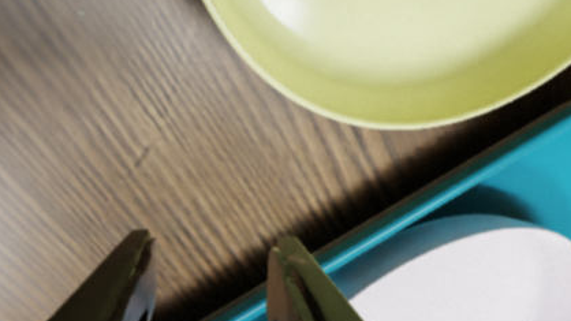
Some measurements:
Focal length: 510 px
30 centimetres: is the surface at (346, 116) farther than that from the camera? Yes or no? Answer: No
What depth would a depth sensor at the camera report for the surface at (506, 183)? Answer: 24.9 centimetres
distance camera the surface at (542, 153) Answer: 24.8 centimetres
